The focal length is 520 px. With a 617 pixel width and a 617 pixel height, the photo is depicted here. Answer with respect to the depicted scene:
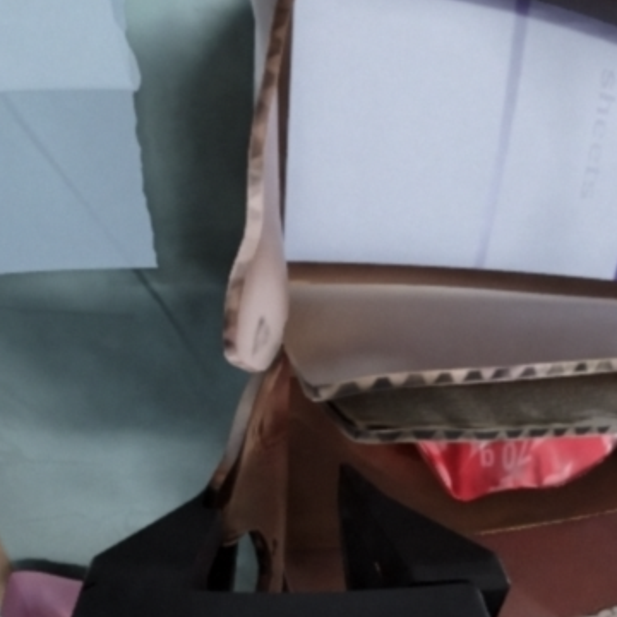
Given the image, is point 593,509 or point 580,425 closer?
point 580,425

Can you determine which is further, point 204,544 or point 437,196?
point 437,196

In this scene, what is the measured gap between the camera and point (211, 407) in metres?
0.33

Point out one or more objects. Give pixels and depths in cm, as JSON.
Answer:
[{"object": "white package", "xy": [475, 177], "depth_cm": 14.8}]

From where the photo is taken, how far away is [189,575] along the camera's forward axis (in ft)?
0.26

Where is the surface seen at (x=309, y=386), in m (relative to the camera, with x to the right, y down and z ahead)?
(0.000, 0.015, 0.097)

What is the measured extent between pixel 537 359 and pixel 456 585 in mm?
49

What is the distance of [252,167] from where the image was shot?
3.70 inches

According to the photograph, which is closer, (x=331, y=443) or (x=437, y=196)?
(x=437, y=196)

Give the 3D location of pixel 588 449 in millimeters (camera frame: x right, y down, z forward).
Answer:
(134, 63, 218)

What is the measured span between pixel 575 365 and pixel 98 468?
33.9cm

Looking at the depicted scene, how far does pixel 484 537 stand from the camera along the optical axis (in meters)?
0.20

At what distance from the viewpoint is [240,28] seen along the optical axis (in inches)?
9.18

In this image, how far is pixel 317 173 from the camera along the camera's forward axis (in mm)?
144

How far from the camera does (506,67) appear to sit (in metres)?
0.13

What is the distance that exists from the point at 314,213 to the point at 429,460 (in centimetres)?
11.7

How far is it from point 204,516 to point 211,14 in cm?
22.8

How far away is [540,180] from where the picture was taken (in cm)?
15.1
